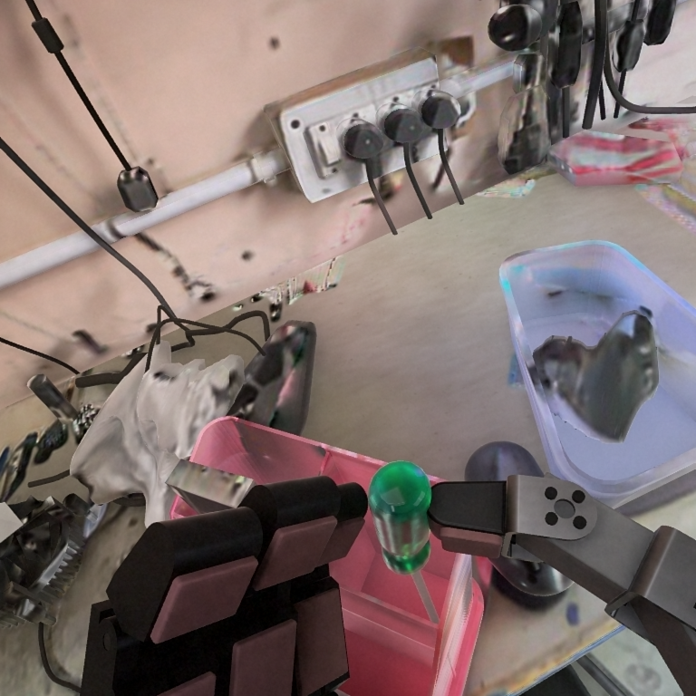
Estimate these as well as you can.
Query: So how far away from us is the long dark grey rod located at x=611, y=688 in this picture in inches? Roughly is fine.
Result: The depth is 14 inches.
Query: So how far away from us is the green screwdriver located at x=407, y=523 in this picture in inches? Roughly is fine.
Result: The depth is 7 inches.
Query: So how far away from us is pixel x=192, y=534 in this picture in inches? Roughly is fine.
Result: The depth is 5 inches.
